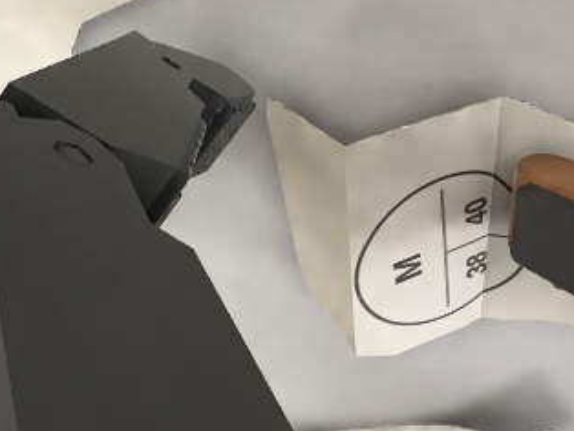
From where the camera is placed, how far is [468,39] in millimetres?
128

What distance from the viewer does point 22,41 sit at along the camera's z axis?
0.17m

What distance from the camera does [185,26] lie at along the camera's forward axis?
0.509 ft

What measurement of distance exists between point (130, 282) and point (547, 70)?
11.4cm

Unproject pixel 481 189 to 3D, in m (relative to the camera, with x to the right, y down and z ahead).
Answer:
(0.052, -0.007, 0.146)

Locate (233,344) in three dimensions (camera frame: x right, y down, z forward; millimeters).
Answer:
(-4, 10, 50)

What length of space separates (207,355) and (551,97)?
0.12 m

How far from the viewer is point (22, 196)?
4.8 centimetres

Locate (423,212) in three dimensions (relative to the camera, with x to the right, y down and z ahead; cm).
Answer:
(3.5, -0.1, 14.3)

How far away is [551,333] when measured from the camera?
0.572 ft

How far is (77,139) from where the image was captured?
61 millimetres

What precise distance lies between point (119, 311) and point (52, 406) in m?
0.01

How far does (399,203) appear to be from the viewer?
5.44 inches

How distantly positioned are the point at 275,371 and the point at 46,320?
0.20m

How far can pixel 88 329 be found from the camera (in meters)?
0.04

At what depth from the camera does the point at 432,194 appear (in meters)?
0.14
